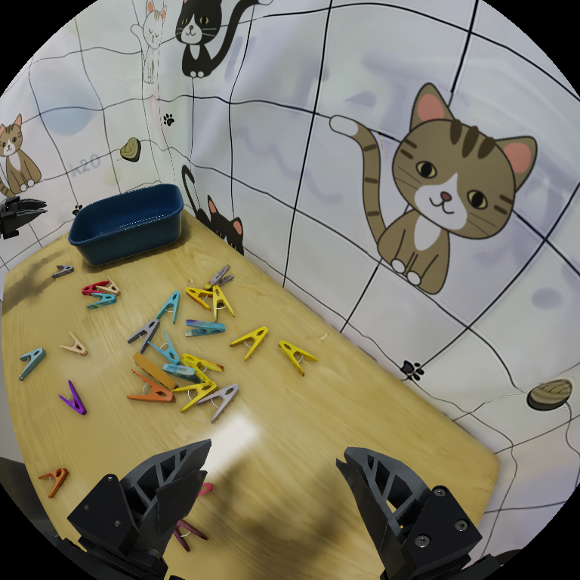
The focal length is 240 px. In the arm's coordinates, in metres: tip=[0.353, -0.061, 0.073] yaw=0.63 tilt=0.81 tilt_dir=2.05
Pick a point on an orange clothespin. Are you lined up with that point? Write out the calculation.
Orange clothespin: pixel (154, 392)
Spot straight below the gripper: (263, 460)
Offset right in the picture ≈ -0.132 m
Offset up in the picture ≈ 0.062 m
Picture right, in the arm's axes = (cos(yaw), sin(yaw)) = (cos(0.63), sin(0.63)) = (0.808, 0.589)
Picture up, in the arm's axes = (-sin(yaw), cos(yaw)) = (-0.589, 0.808)
Move = offset right · picture right + offset up · picture up = -0.132 · (0.808, 0.589) + 0.062 · (-0.589, 0.808) = (-0.143, -0.028) m
New position = tip + move = (0.353, -0.061) + (-0.143, -0.028) = (0.210, -0.089) m
Distance to move = √((-0.143)² + (-0.028)²) = 0.146 m
Lined up (within 0.02 m)? 0.146 ≥ 0.02, so no
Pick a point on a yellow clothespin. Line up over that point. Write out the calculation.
Yellow clothespin: pixel (288, 352)
Spot straight below the gripper: (263, 460)
Offset right in the picture ≈ 0.027 m
Offset up in the picture ≈ 0.137 m
Picture right, in the arm's axes = (cos(yaw), sin(yaw)) = (cos(0.63), sin(0.63)) = (0.808, 0.589)
Picture up, in the arm's axes = (-sin(yaw), cos(yaw)) = (-0.589, 0.808)
Move = offset right · picture right + offset up · picture up = 0.027 · (0.808, 0.589) + 0.137 · (-0.589, 0.808) = (-0.059, 0.127) m
New position = tip + move = (0.353, -0.061) + (-0.059, 0.127) = (0.294, 0.066) m
Distance to move = √((-0.059)² + 0.127²) = 0.140 m
Already lined up (within 0.02 m)? 0.140 ≥ 0.02, so no
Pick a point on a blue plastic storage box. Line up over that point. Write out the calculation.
Blue plastic storage box: pixel (137, 231)
Spot straight below the gripper: (263, 460)
Offset right in the picture ≈ -0.243 m
Offset up in the picture ≈ 0.302 m
Picture right, in the arm's axes = (cos(yaw), sin(yaw)) = (cos(0.63), sin(0.63)) = (0.808, 0.589)
Picture up, in the arm's axes = (-sin(yaw), cos(yaw)) = (-0.589, 0.808)
Move = offset right · picture right + offset up · picture up = -0.243 · (0.808, 0.589) + 0.302 · (-0.589, 0.808) = (-0.374, 0.101) m
New position = tip + move = (0.353, -0.061) + (-0.374, 0.101) = (-0.021, 0.040) m
Distance to move = √((-0.374)² + 0.101²) = 0.387 m
Already lined up (within 0.02 m)? 0.387 ≥ 0.02, so no
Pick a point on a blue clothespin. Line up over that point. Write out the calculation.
Blue clothespin: pixel (209, 326)
Spot straight below the gripper: (263, 460)
Offset right in the picture ≈ -0.079 m
Offset up in the picture ≈ 0.159 m
Picture right, in the arm's axes = (cos(yaw), sin(yaw)) = (cos(0.63), sin(0.63)) = (0.808, 0.589)
Picture up, in the arm's axes = (-sin(yaw), cos(yaw)) = (-0.589, 0.808)
Move = offset right · picture right + offset up · picture up = -0.079 · (0.808, 0.589) + 0.159 · (-0.589, 0.808) = (-0.157, 0.082) m
New position = tip + move = (0.353, -0.061) + (-0.157, 0.082) = (0.196, 0.021) m
Distance to move = √((-0.157)² + 0.082²) = 0.177 m
Already lined up (within 0.02 m)? 0.177 ≥ 0.02, so no
